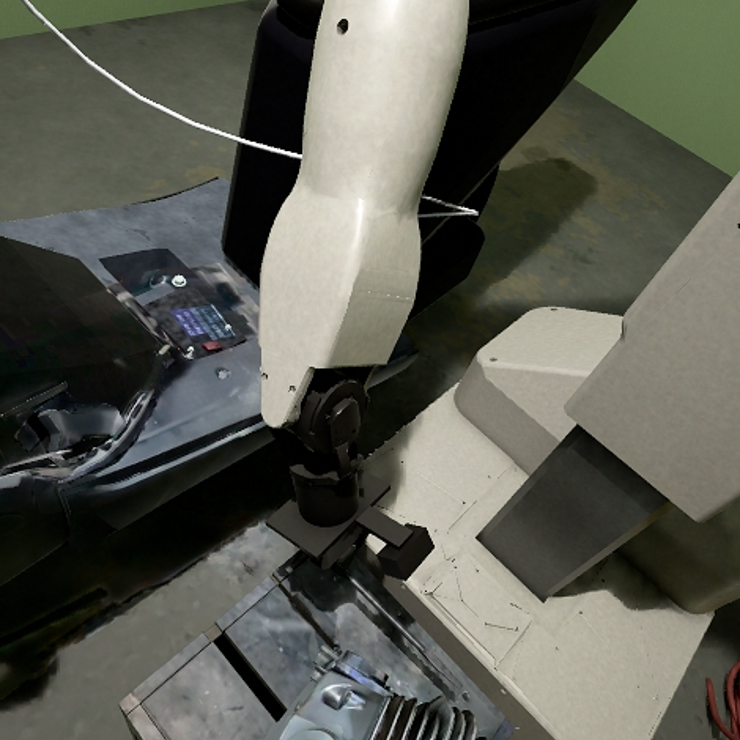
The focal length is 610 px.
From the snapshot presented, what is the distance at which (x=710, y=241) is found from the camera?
44.6 centimetres

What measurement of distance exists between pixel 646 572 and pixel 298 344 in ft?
2.272

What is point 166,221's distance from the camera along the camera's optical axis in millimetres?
981

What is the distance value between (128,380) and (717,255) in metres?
0.582

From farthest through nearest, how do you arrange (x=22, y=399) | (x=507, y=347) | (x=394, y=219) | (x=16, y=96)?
(x=16, y=96), (x=507, y=347), (x=22, y=399), (x=394, y=219)

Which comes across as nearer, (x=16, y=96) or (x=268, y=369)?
(x=268, y=369)

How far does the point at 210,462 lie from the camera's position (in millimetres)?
750

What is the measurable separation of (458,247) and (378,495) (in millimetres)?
688

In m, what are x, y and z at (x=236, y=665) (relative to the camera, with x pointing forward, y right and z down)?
(0.842, -0.183, 0.405)

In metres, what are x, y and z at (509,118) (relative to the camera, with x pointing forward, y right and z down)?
(0.918, 0.208, -0.376)

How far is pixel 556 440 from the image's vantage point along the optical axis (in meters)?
0.873

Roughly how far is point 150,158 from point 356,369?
1.355m

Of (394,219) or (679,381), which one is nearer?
(394,219)

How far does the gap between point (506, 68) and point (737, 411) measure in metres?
0.561

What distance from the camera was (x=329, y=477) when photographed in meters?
0.507

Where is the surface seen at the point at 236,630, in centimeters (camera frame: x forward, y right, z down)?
(62.9, -13.7, 26.7)

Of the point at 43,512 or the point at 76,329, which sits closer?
the point at 43,512

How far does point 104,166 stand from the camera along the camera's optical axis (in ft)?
5.017

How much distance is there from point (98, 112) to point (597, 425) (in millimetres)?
1611

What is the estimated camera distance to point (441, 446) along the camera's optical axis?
942 millimetres

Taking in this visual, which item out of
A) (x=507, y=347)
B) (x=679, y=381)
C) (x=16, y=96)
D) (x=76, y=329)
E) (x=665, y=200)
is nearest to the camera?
(x=679, y=381)

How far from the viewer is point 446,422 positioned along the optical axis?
3.188ft

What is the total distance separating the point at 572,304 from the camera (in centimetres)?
162.0
